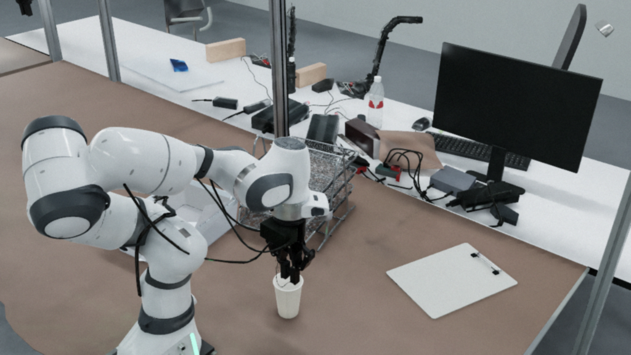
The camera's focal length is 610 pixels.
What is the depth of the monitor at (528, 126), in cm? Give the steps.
Actual span ≈ 54.1 cm
Edges: (434, 105), (586, 140)
Span in pixels = √((586 − 434)² + (140 − 105)²) = 156 px
Distance = focal length × actual span / span in pixels = 610 × 54.1 / 156 = 211.5 cm
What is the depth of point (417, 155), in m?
2.16
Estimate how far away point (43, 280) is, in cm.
169.9
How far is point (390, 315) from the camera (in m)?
1.60
